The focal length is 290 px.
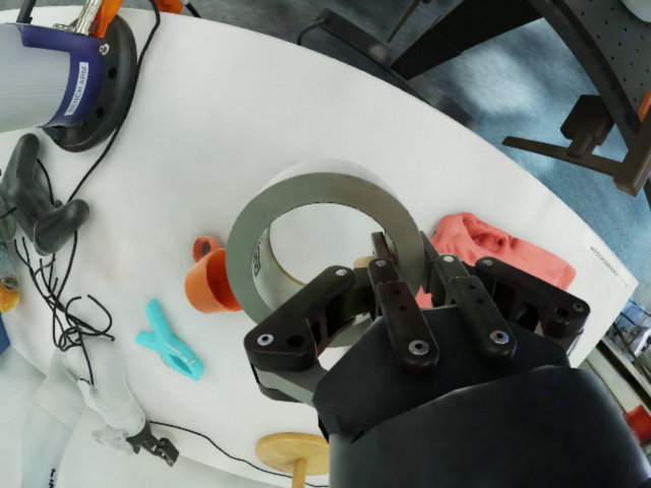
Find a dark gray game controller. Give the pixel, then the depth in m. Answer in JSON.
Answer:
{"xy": [43, 217], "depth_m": 0.219}

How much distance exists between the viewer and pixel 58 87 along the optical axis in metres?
0.14

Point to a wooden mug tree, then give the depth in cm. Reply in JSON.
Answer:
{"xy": [313, 458], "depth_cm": 40.5}

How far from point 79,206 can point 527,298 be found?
1.240 feet

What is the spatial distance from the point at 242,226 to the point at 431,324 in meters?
0.10

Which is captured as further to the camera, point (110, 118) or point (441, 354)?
point (110, 118)

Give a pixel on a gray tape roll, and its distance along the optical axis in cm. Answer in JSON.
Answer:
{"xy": [271, 283], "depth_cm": 17.2}

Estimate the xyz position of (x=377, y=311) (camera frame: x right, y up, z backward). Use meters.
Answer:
(0.020, -0.026, -0.107)

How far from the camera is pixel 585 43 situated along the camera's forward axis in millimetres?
139

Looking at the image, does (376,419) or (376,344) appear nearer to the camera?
(376,419)

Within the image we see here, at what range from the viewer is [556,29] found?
150 mm

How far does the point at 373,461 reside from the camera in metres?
0.04

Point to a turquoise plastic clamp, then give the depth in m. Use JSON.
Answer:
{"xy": [172, 346], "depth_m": 0.308}

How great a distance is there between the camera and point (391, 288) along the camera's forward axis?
0.333 ft

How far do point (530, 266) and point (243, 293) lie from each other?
26.3 centimetres

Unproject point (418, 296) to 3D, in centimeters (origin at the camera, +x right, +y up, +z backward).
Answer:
(8.3, -4.7, -24.8)

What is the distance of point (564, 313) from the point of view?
82mm

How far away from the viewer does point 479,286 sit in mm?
96

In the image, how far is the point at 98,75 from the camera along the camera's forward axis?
0.590 feet

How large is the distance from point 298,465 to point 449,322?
470mm

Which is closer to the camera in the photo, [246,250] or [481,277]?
[481,277]
